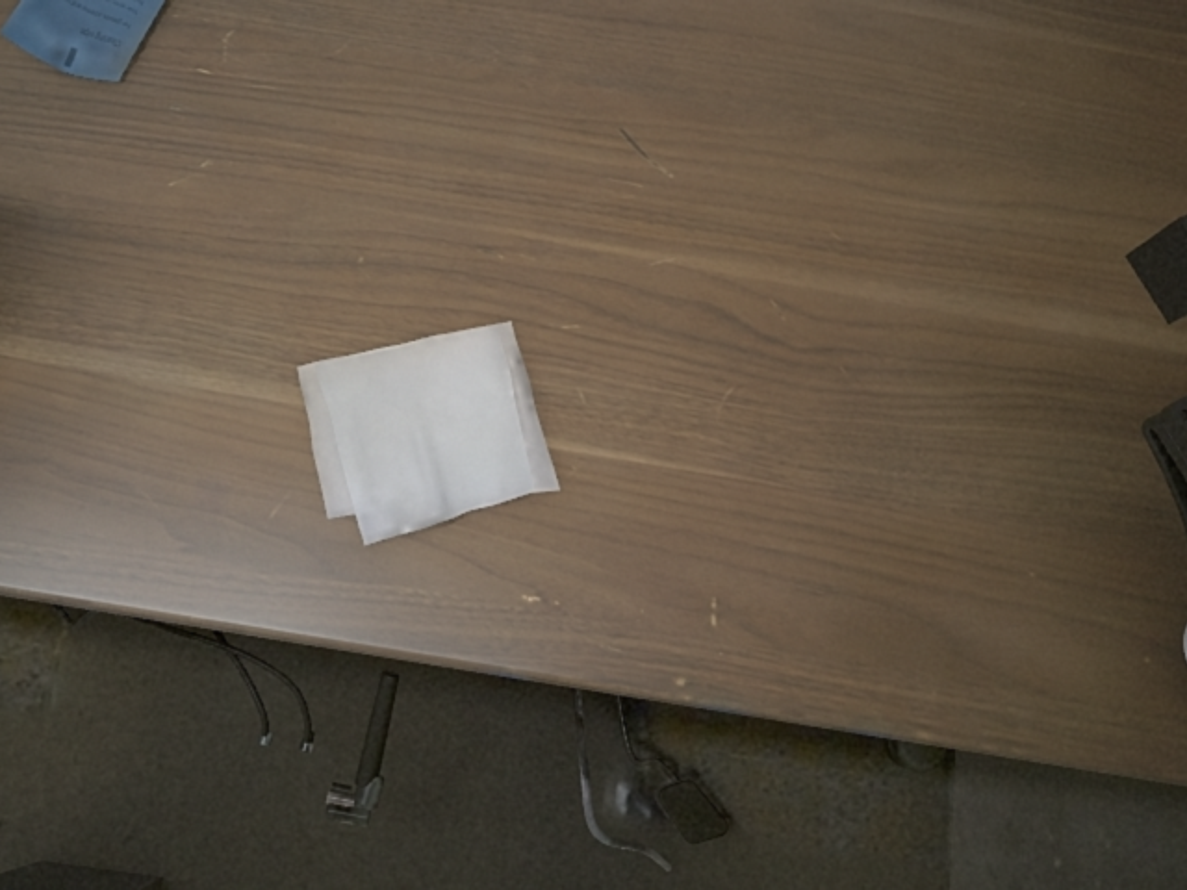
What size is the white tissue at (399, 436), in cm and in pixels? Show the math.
Real size ≈ 10.8 cm
Edges: (315, 460), (533, 400)
Size in the image = √((533 - 315)² + (460 - 400)²) = 226 px
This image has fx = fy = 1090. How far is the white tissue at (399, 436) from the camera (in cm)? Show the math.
Distance from the camera = focal length × real size / size in the image = 1090 × 10.8 / 226 = 52.1 cm
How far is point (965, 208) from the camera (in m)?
0.576
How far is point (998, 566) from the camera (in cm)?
52.6
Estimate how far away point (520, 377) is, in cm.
53.0
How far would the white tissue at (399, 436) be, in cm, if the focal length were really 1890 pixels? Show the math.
Distance from the camera = focal length × real size / size in the image = 1890 × 10.8 / 226 = 90.3 cm
